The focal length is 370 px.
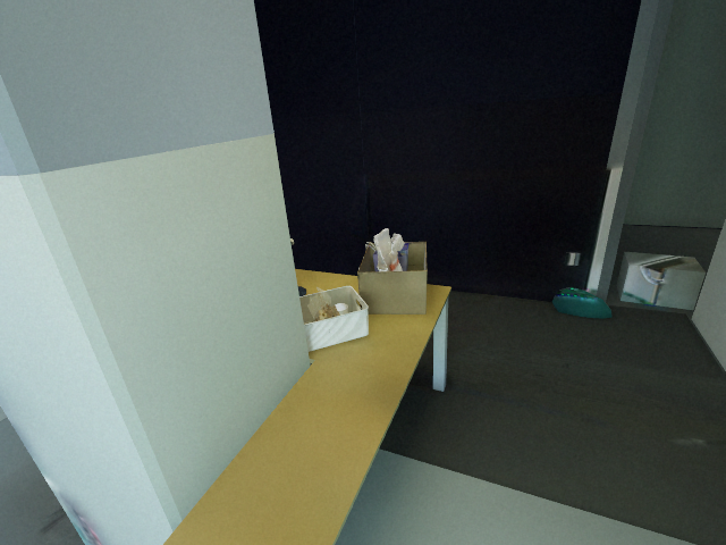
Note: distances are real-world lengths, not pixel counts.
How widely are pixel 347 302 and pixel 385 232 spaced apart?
0.45m

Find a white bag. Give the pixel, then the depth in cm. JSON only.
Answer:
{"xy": [389, 253], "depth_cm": 204.8}

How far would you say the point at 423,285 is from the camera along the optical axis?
77.61 inches

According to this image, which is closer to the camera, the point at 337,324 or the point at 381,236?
the point at 337,324

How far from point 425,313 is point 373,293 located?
1.009 feet

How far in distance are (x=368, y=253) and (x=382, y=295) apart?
0.39 meters

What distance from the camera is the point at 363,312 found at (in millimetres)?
1828

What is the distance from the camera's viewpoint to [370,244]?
2.39m

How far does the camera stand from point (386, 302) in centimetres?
204.1

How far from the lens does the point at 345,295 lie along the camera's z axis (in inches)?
82.14

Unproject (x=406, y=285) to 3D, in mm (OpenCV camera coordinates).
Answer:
(232, 69, 1983)

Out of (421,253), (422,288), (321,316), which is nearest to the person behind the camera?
(321,316)

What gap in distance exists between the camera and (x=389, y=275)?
196.9 centimetres

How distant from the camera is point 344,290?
207.2 centimetres

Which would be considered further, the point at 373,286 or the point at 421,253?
the point at 421,253

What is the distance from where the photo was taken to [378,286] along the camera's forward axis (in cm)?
200.5

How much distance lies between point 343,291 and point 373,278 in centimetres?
20.1

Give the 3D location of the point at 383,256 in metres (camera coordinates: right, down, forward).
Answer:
(0.114, -0.089, 2.028)
